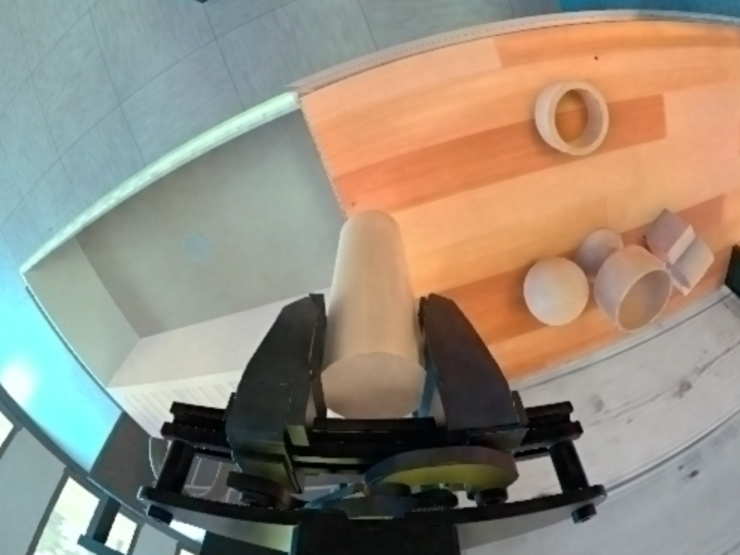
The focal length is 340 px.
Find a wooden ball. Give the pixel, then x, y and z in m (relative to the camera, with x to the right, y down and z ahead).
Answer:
(552, 276), at (0.103, 0.001, 0.173)

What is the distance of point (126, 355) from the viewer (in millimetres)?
338

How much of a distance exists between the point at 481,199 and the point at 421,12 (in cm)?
58.7

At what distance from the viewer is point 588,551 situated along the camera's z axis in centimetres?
12.5

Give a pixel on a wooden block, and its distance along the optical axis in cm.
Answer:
(663, 236), 17.1 cm

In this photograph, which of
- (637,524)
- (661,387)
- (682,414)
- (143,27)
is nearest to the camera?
(637,524)

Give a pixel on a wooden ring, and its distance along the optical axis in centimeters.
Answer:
[593, 142], 14.6 centimeters

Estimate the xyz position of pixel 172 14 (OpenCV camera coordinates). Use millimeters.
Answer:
(-440, -573, 497)

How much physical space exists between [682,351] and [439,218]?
0.801 ft

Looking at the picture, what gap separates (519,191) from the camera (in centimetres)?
17.8

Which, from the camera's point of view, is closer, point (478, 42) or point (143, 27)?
point (478, 42)

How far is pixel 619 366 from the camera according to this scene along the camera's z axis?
8.67 inches

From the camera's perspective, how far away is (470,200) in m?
0.182

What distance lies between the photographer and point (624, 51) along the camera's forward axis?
5.02 inches

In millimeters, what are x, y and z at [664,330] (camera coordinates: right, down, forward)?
(262, 52, 221)

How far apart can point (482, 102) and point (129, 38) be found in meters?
0.859

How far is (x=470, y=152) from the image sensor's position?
16.8cm

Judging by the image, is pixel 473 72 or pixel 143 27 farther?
pixel 143 27

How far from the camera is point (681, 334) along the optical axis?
20.7cm

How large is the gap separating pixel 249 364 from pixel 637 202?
244 mm

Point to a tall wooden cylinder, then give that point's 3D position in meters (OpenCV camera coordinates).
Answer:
(382, 308), at (0.003, 0.008, 0.091)
